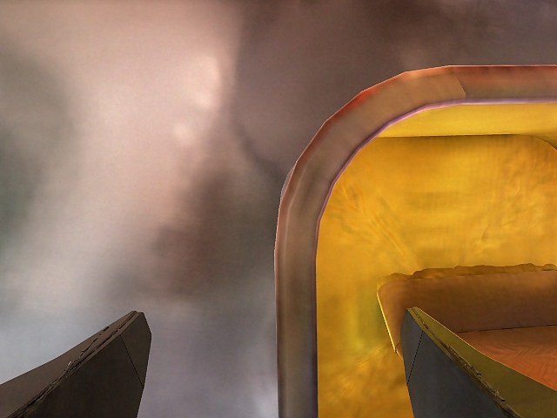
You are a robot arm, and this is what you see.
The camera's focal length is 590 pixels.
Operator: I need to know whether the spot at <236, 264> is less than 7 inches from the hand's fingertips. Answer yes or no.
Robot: yes
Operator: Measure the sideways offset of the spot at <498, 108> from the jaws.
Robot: right: 2.0 inches
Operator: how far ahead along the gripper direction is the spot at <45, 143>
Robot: ~3.1 inches
